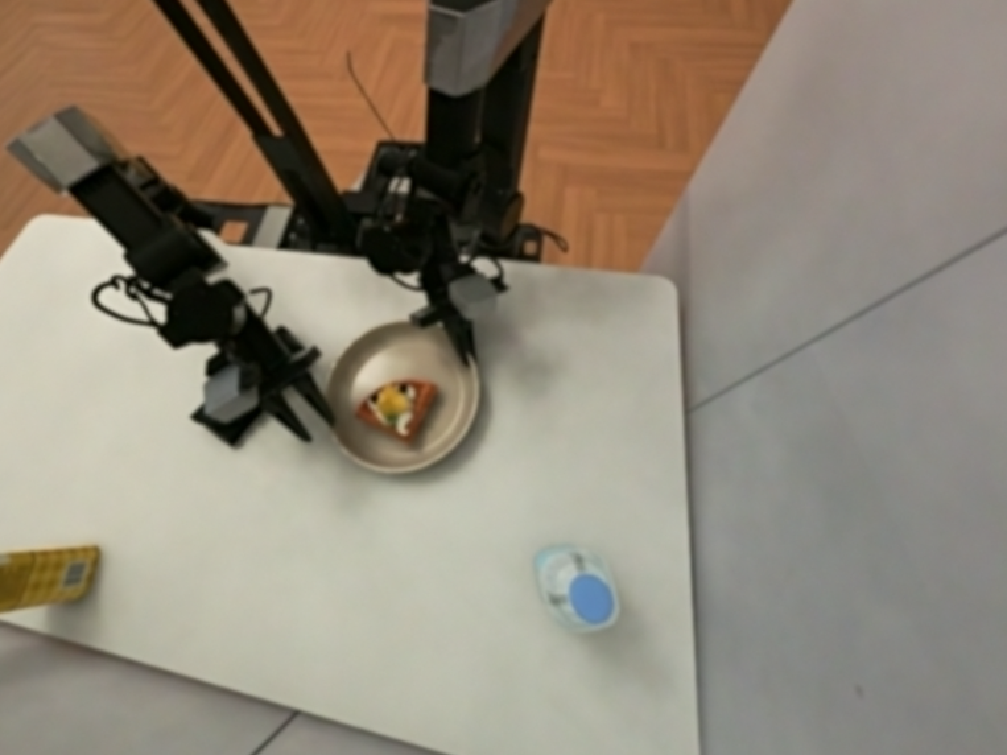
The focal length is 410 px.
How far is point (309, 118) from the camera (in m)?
1.920
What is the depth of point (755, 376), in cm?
39.9
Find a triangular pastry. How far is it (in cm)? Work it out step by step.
Pixel: (383, 411)
Endpoints: (381, 430), (407, 378)
Apparent size = √((407 − 381)² + (430 − 378)²) = 58 px
Physical size ≈ 7.3 cm
Depth = focal length × physical size ÷ apparent size = 410 × 7.3 ÷ 58 = 51.6 cm
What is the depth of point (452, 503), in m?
0.505
